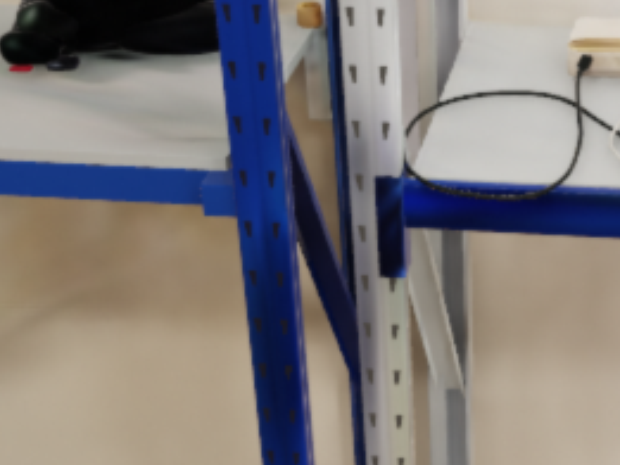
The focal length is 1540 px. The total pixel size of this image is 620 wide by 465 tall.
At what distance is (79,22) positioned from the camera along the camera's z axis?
5.359ft

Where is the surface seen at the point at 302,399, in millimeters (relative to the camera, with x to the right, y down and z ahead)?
(-7, 159, 1471)

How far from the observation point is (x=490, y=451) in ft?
6.463

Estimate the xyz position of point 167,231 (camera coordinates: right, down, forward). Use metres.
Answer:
(-0.173, 0.000, 1.925)

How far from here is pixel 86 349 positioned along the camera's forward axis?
2037mm

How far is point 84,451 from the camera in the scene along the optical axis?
6.947 ft

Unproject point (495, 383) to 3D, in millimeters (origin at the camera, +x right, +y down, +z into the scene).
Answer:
(232, 189, 1920)

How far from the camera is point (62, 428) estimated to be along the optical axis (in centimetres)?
210.6

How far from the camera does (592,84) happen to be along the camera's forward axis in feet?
4.987

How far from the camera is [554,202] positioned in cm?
131.6

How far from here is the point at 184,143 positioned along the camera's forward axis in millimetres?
1444

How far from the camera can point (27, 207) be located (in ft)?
6.413
